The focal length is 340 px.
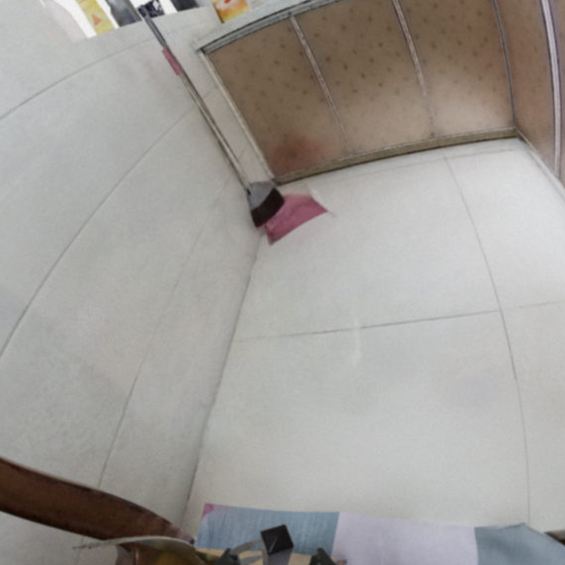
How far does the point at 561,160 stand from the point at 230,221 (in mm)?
1178

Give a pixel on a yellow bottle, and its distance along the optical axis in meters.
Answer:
(94, 9), 0.678 meters

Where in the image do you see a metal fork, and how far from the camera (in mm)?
(184,549), 135 mm

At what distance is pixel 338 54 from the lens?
1112 millimetres

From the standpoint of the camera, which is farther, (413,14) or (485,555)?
(413,14)

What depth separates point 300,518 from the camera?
0.851ft

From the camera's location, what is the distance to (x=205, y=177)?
1106 millimetres

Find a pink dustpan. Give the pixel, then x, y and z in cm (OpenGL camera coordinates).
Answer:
(288, 209), at (2.9, 31.4, -145.6)

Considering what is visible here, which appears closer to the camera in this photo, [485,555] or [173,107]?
[485,555]

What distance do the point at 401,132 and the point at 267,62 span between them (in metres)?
0.622

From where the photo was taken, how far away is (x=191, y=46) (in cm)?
112.8

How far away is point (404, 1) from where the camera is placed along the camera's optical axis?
0.895 metres

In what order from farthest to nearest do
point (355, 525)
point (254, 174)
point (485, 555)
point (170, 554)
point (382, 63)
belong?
point (254, 174) > point (382, 63) > point (355, 525) > point (485, 555) > point (170, 554)

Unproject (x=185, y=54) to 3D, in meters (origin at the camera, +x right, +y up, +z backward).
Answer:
(-0.360, 0.887, -1.083)

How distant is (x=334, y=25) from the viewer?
102.2cm

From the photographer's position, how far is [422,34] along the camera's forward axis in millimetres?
975

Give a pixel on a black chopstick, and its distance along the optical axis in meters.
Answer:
[277, 560], 0.070 meters

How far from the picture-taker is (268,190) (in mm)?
1290

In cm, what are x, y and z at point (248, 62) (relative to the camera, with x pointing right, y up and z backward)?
(-12.7, 89.2, -118.4)

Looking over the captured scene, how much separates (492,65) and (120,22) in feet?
4.429

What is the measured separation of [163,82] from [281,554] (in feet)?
3.969
